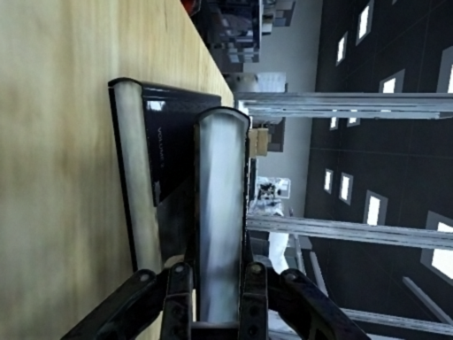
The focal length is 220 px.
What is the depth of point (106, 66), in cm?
15.6
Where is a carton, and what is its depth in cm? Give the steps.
Pixel: (260, 137)
Endpoints: (261, 155), (262, 128)
Size in the image = √((262 − 261)² + (155 − 128)²) = 27 px
Physical size ≈ 19.5 cm
Distance = focal length × physical size ÷ size in the image = 220 × 19.5 ÷ 27 = 158.9 cm
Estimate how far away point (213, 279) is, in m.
0.142
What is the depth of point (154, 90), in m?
0.170
